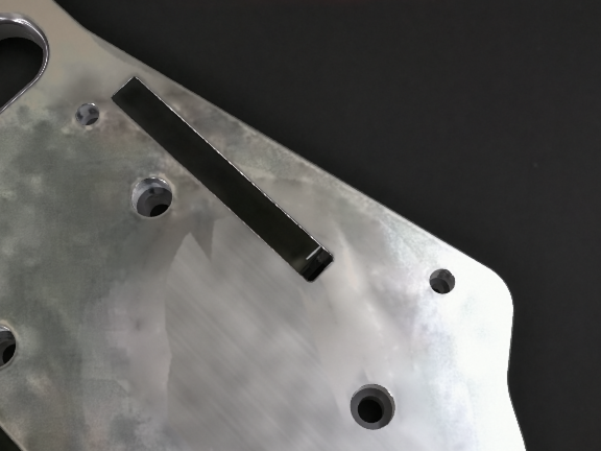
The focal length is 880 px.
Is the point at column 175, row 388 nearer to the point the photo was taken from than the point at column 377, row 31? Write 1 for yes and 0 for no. 1
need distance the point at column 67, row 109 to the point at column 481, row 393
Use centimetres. 16.9
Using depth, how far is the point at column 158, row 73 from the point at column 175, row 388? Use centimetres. 11.0
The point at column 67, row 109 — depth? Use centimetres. 30.5
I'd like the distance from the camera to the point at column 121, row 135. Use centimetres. 30.2
